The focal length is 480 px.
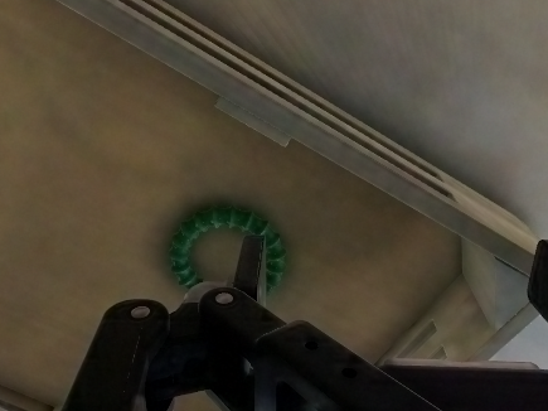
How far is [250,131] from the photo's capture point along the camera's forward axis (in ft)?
0.761

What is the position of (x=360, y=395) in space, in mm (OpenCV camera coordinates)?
(14, 30, 77)

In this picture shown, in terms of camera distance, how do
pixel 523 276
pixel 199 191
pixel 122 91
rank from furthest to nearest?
pixel 199 191 → pixel 122 91 → pixel 523 276

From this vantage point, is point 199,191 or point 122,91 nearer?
point 122,91

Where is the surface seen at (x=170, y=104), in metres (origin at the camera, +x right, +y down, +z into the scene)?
(-0.049, -0.048, 0.227)

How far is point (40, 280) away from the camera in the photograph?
27.8 cm

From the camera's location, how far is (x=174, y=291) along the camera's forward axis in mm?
277

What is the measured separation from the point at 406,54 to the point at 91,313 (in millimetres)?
226

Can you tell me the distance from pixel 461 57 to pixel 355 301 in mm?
139

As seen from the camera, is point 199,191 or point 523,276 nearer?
point 523,276

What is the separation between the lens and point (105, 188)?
0.249 meters

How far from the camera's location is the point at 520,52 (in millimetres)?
215

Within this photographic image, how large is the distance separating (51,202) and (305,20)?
0.160 m

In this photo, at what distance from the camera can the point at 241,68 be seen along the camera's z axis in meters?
0.190

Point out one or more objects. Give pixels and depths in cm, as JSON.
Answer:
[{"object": "green ring", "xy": [272, 255], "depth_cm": 25.2}]

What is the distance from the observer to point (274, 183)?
9.59 inches

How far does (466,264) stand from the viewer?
0.250 metres

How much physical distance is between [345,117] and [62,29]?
5.23 inches
